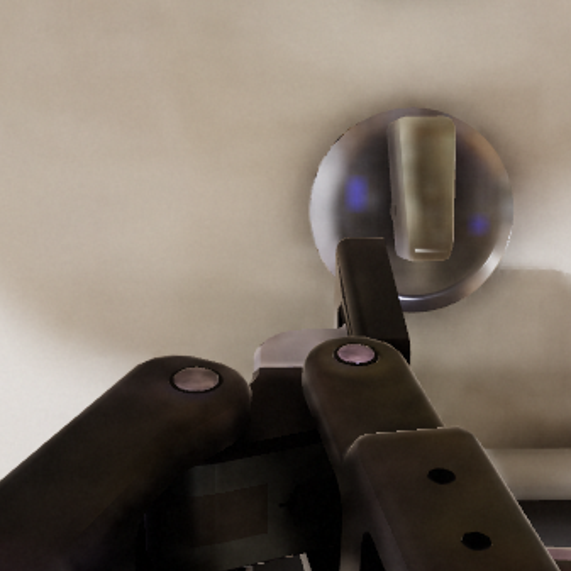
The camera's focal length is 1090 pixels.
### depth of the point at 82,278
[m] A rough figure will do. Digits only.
0.21

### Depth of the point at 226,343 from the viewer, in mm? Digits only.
208

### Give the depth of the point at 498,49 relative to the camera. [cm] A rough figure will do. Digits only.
21

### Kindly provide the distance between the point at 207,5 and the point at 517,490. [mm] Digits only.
104

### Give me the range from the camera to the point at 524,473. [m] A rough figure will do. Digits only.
0.19

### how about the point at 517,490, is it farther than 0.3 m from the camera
No.

